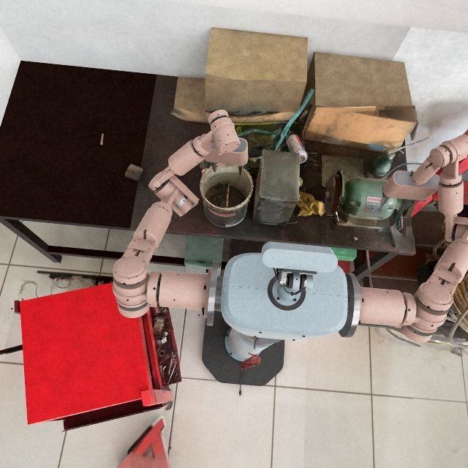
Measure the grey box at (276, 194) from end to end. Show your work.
Physical size ≈ 29.4 cm
Opposite edges: (274, 224), (280, 151)
Apparent size = √((280 − 274)² + (224 − 151)²) = 73 px
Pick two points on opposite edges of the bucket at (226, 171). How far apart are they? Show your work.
Physical size ≈ 18.1 cm
Opposite edges: (201, 195), (251, 195)
Apparent size = 251 − 201 = 50 px
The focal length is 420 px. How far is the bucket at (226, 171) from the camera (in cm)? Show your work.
Depth = focal length × physical size ÷ apparent size = 420 × 18.1 ÷ 50 = 152.0 cm
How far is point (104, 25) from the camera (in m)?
1.672
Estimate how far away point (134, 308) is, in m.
1.083
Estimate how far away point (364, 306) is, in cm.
105.7
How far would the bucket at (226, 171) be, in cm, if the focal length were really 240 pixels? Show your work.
Depth = focal length × physical size ÷ apparent size = 240 × 18.1 ÷ 50 = 86.9 cm
